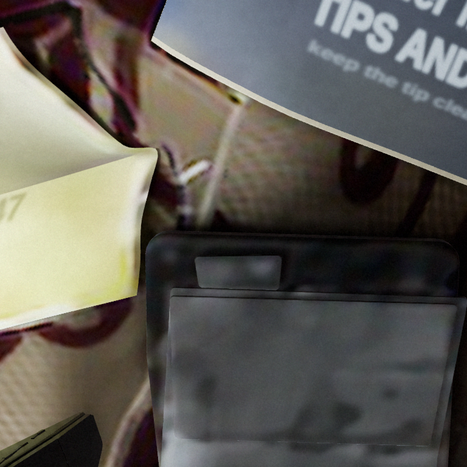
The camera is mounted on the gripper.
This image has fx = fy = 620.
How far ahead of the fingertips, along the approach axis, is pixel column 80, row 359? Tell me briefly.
About 2.2 centimeters along the axis.
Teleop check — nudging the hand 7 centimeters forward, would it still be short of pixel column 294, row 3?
Nope
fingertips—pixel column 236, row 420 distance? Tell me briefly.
2.6 centimeters away.
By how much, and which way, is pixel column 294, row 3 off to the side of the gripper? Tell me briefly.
Looks like 0.2 centimeters left.
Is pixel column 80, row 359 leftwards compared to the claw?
Yep
